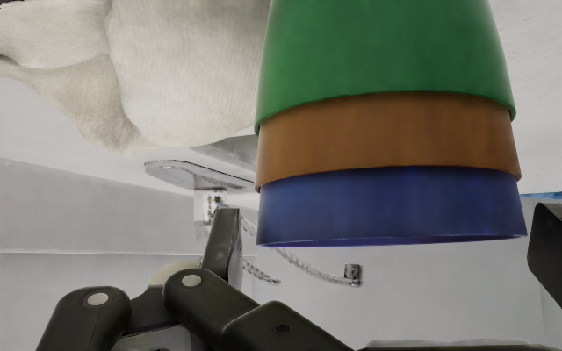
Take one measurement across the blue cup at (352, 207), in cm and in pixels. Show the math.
True size ≈ 6.8 cm
Edges: (259, 211), (520, 200)
Apparent size = sqrt((520 - 259)^2 + (211 - 200)^2) = 261 px
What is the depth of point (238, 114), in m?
0.254
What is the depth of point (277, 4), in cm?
15.6
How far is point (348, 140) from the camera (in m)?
0.129
